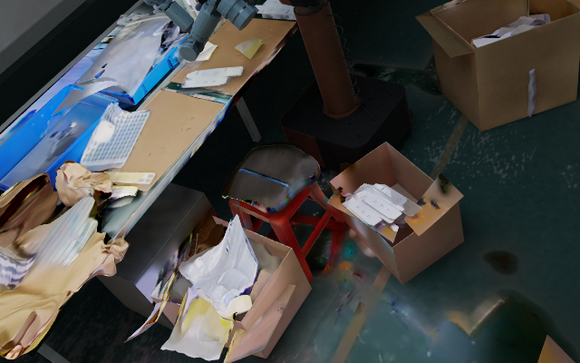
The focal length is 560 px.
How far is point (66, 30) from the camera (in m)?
3.330
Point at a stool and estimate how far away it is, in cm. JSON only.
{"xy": [271, 185], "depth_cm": 228.6}
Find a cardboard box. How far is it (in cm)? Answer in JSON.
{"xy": [405, 184], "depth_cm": 263.6}
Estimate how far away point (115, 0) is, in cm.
340.7
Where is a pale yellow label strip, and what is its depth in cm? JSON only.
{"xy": [142, 177], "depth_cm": 217.3}
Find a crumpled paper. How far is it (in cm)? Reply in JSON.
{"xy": [82, 240], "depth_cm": 202.1}
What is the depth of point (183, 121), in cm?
234.7
